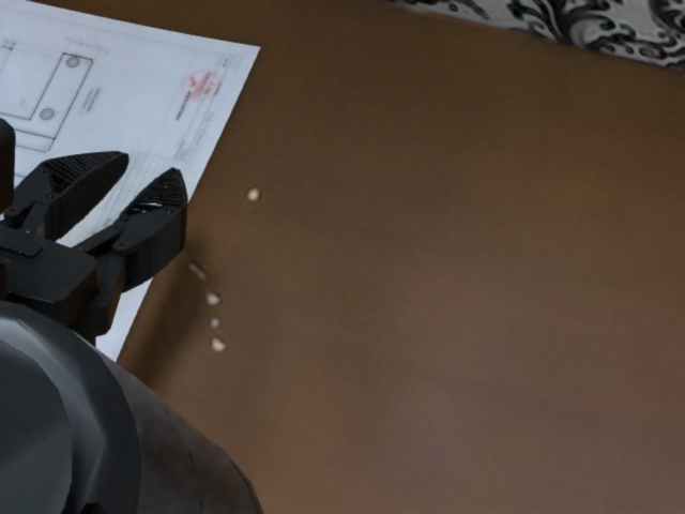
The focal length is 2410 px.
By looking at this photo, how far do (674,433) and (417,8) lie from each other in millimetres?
319

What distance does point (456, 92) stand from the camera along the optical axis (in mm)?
1368

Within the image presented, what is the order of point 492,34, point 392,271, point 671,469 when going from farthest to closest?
point 492,34 → point 392,271 → point 671,469

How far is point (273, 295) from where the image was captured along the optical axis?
4.279 feet

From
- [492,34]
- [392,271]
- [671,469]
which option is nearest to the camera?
[671,469]

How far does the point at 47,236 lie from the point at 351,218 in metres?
0.18

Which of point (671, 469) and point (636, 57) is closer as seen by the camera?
point (671, 469)

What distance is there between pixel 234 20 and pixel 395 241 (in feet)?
0.62

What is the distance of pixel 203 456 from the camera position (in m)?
0.62

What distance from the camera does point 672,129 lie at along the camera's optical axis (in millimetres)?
1338

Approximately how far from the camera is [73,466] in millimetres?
549

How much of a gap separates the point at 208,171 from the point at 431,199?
129 mm

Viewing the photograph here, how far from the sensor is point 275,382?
1.27 m

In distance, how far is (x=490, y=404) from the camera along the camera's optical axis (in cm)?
125.2

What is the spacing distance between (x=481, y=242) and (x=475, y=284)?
0.089ft

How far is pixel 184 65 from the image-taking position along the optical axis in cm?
139.6

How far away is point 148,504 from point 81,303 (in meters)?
0.61

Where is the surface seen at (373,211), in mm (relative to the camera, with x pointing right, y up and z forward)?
(17, 25, 1328)

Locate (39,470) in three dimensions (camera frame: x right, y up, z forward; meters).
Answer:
(-0.068, -0.048, 0.541)

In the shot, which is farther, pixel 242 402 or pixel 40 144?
pixel 40 144

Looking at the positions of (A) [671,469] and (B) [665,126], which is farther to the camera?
(B) [665,126]

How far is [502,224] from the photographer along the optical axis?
1.31 meters

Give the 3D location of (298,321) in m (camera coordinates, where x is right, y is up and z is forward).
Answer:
(-0.024, -0.035, 1.293)
